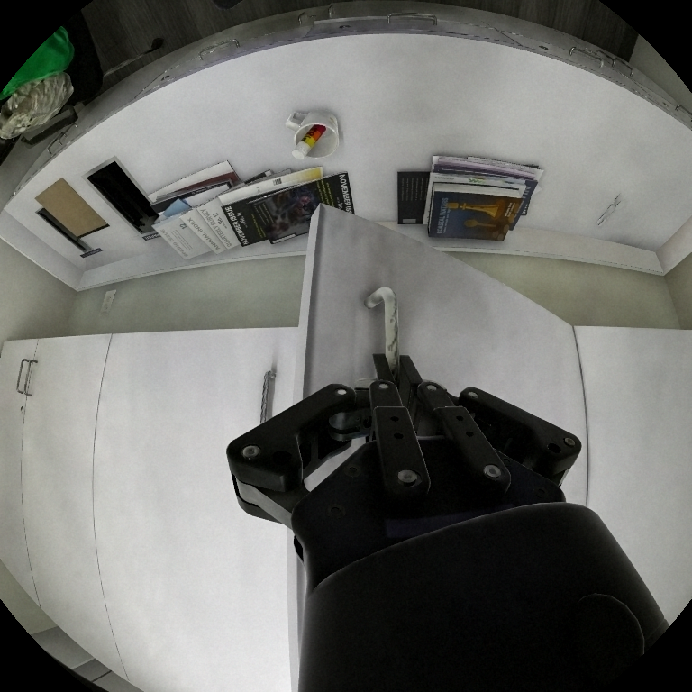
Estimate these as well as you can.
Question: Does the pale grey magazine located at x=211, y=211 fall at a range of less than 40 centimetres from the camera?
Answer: No

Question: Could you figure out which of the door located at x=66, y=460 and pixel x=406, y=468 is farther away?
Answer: The door located at x=66, y=460

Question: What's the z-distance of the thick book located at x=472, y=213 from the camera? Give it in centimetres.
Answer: 68.3 centimetres

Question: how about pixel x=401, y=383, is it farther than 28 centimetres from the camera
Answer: No

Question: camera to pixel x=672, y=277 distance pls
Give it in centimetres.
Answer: 64.4 centimetres

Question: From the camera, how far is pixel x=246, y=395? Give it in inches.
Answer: 16.7 inches

